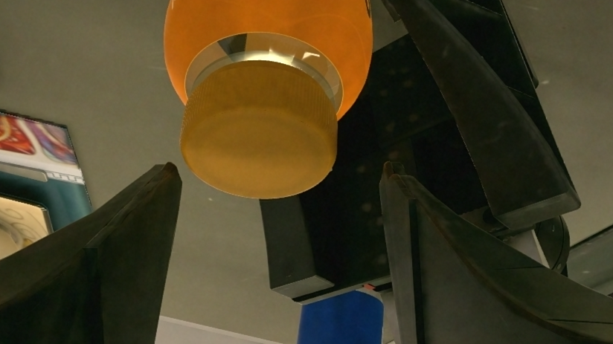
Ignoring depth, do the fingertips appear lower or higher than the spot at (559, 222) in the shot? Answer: Higher.
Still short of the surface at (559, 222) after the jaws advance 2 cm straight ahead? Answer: Yes.
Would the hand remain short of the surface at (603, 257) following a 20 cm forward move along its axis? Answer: No.
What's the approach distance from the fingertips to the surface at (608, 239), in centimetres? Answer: 10.2 cm.
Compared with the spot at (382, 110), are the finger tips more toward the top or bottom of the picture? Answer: Bottom.
